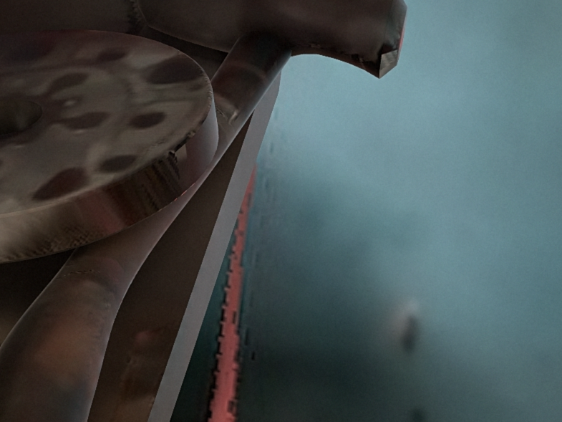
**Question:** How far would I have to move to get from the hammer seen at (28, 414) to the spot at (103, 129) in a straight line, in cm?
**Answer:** The straight-line distance between the hammer seen at (28, 414) and the spot at (103, 129) is 10.0 cm.

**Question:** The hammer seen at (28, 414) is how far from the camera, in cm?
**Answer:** Relative to the camera, the hammer seen at (28, 414) sits at a depth of 47.2 cm.

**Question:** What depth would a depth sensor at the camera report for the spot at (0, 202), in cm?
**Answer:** The spot at (0, 202) is at a depth of 52.3 cm.

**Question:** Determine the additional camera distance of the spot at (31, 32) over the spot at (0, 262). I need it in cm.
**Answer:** The spot at (31, 32) is farther from the camera than the spot at (0, 262) by 8.3 cm.

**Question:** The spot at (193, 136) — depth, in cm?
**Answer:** The camera's distance to the spot at (193, 136) comes out to 54.3 cm.

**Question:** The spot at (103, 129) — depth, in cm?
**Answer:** The estimated depth of the spot at (103, 129) from the camera is 55.0 cm.

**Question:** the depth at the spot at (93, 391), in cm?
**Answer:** Seen from the camera, the spot at (93, 391) lies at a depth of 49.8 cm.

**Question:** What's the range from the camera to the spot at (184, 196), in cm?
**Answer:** The spot at (184, 196) has a depth from the camera of 56.7 cm.

